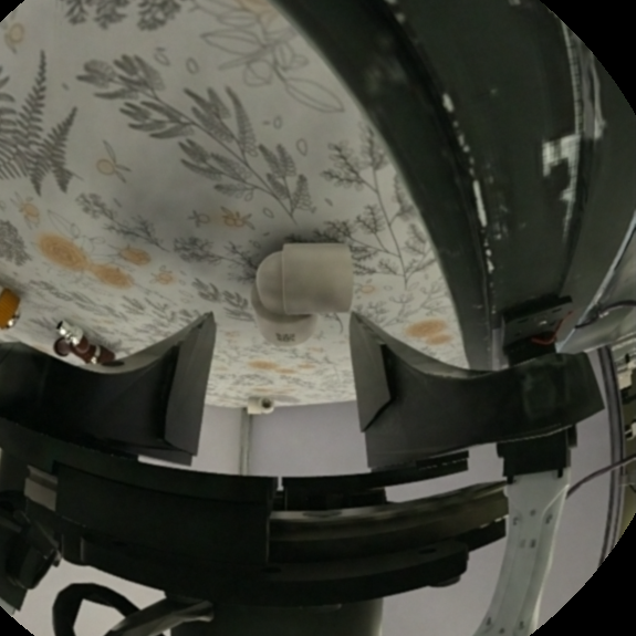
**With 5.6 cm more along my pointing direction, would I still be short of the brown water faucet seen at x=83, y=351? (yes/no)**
No

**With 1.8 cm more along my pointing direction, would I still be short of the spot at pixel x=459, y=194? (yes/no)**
Yes

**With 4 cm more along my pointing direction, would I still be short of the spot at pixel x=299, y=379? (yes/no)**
Yes

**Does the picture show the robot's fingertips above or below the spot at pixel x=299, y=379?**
Above

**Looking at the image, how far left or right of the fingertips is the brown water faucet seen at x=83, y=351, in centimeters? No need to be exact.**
Left 24 cm

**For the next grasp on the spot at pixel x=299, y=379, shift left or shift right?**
Right

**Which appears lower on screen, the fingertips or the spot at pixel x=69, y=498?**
The spot at pixel x=69, y=498

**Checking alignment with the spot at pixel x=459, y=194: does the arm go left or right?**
Right

